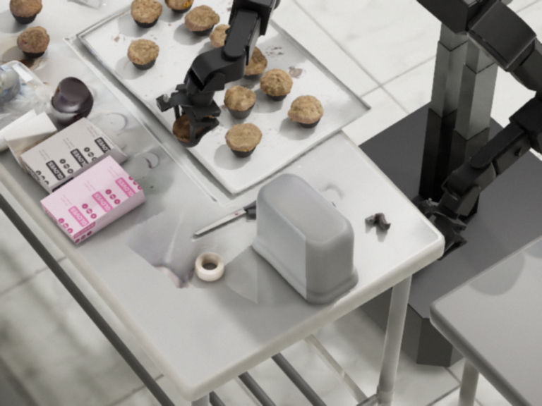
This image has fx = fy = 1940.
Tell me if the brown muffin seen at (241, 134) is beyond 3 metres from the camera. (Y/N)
Y
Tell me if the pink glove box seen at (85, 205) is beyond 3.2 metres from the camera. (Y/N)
Y
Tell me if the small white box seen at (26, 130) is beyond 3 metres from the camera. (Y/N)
Y
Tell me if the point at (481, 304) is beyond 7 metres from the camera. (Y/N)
N
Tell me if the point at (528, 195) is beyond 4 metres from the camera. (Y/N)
Y
